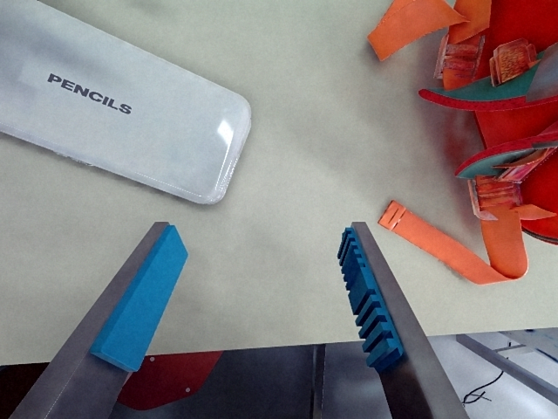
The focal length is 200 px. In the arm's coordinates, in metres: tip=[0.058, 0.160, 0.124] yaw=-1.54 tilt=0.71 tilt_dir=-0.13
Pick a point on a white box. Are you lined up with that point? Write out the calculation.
White box: at (138, 98)
Where the gripper would land if lowered vertically: (256, 226)
Gap right in the picture ≈ -0.081 m
Gap up in the picture ≈ 0.091 m
Picture right, in the arm's axes = (cos(yaw), sin(yaw)) = (cos(-1.54), sin(-1.54)) = (0.031, -1.000)
Picture up, in the arm's axes = (-sin(yaw), cos(yaw)) = (1.000, 0.031)
Move = gap right × picture right + gap up × picture up = -0.081 × (0.031, -1.000) + 0.091 × (1.000, 0.031) = (0.088, 0.084) m
Goal = tip + move = (0.058, 0.160) + (0.088, 0.084) = (0.146, 0.244) m
Distance to move = √(0.088² + 0.084²) = 0.122 m
Lined up (within 0.02 m)? 0.122 ≥ 0.02, so no
